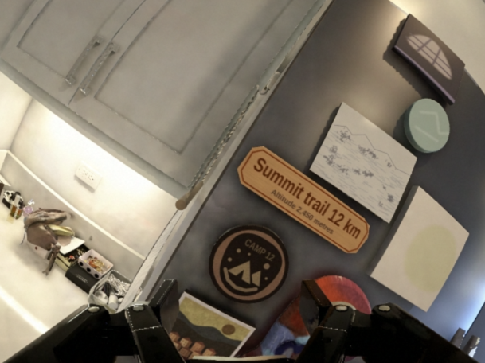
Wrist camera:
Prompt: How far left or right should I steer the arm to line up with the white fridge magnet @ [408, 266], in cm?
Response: right: 14.4 centimeters

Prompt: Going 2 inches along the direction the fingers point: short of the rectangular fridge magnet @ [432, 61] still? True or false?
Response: false

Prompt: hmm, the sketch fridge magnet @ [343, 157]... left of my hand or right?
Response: right

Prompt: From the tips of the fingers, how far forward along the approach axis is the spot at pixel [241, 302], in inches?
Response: 1.4 inches

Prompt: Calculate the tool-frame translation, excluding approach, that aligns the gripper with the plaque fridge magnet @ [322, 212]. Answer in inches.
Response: right: 2.4 inches and up: 1.7 inches

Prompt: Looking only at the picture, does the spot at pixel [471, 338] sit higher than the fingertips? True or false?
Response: false

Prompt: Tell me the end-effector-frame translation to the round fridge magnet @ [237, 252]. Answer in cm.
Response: left: 0.2 centimeters, up: 1.5 centimeters and forward: 3.7 centimeters

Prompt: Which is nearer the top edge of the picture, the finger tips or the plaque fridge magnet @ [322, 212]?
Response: the plaque fridge magnet @ [322, 212]

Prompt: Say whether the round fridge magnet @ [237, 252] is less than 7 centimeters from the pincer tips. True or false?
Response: true

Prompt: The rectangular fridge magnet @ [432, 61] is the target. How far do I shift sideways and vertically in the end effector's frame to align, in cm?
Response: right: 18.8 centimeters and up: 18.3 centimeters

